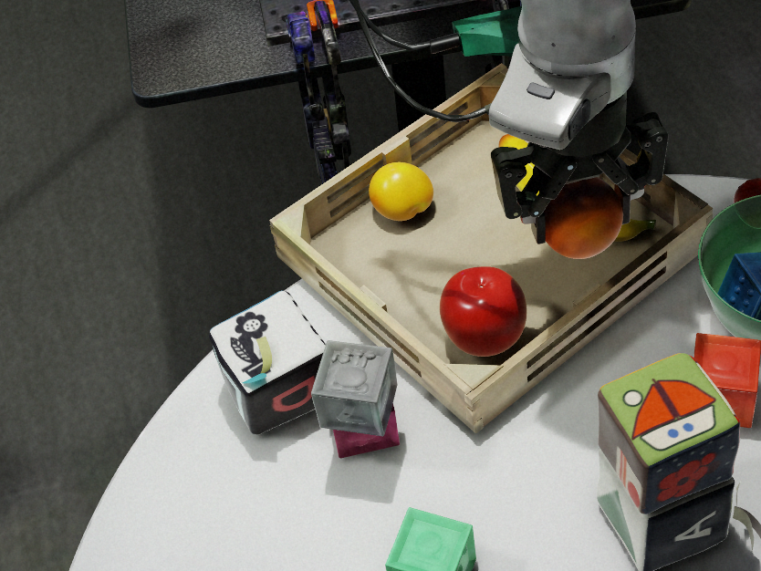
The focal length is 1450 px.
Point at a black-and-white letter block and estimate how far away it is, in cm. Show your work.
Pixel: (277, 374)
Edge pixels: (247, 308), (301, 415)
Apparent size = sqrt((301 - 247)**2 + (415 - 308)**2) = 120 px
Real size ~ 10.5 cm
Depth = focal length * real size / apparent size = 1450 * 10.5 / 120 = 126.9 cm
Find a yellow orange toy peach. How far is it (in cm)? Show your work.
Pixel: (386, 190)
Edge pixels: (374, 206), (426, 175)
Apparent size = sqrt((426 - 374)**2 + (206 - 175)**2) = 61 px
Real size ~ 5.8 cm
Depth = focal length * real size / apparent size = 1450 * 5.8 / 61 = 137.9 cm
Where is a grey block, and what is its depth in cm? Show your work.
Pixel: (368, 379)
Edge pixels: (348, 431), (360, 344)
Apparent size = sqrt((360 - 348)**2 + (431 - 344)**2) = 88 px
Real size ~ 7.4 cm
Depth = focal length * real size / apparent size = 1450 * 7.4 / 88 = 121.9 cm
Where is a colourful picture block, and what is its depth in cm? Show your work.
Pixel: (641, 411)
Edge pixels: (640, 368), (695, 492)
Apparent size = sqrt((695 - 640)**2 + (492 - 368)**2) = 136 px
Real size ~ 10.2 cm
Depth = focal length * real size / apparent size = 1450 * 10.2 / 136 = 108.7 cm
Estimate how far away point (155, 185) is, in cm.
250.8
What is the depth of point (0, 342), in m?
2.31
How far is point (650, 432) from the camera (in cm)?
104.8
